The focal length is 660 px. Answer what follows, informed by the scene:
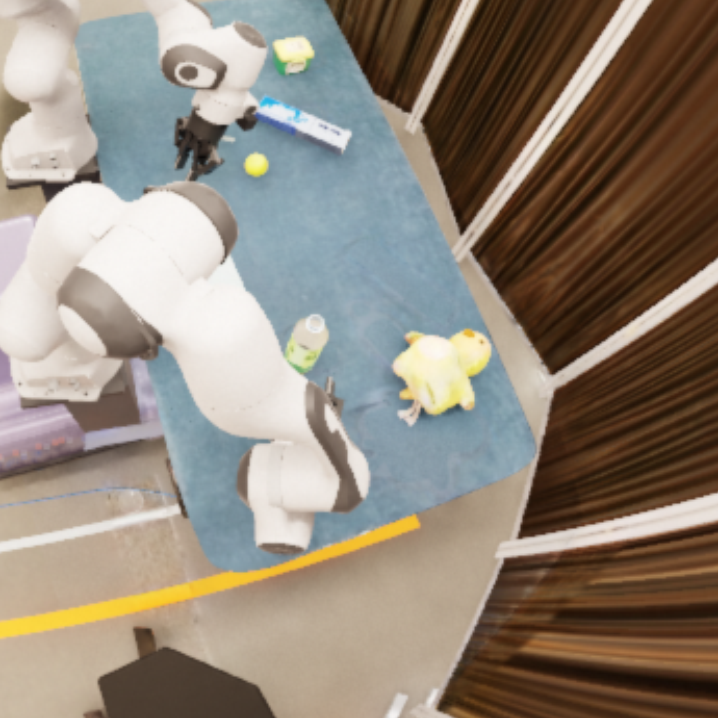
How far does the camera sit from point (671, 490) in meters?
1.301

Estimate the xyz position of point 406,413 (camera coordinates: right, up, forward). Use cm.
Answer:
(9.5, -10.8, 132.3)

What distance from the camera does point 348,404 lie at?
4.288 ft

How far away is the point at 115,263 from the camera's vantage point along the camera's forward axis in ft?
1.949

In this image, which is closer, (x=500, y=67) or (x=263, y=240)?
(x=263, y=240)

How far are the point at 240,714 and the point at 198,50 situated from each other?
4.374 feet

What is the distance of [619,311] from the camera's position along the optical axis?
1.759m

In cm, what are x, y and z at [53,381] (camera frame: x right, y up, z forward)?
(-54.8, -5.4, 111.4)

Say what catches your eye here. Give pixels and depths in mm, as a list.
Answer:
- yellow plush toy (427, 377): 1262 mm

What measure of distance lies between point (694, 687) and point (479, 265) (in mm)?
1599

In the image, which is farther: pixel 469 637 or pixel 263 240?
pixel 469 637

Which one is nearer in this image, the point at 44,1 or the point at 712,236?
the point at 44,1

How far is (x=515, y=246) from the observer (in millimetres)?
2029

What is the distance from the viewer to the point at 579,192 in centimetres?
167.6

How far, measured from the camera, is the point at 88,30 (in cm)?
145.8

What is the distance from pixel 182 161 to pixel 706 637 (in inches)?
51.05

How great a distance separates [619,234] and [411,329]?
669 millimetres

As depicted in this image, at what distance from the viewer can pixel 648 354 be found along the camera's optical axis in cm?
161.7
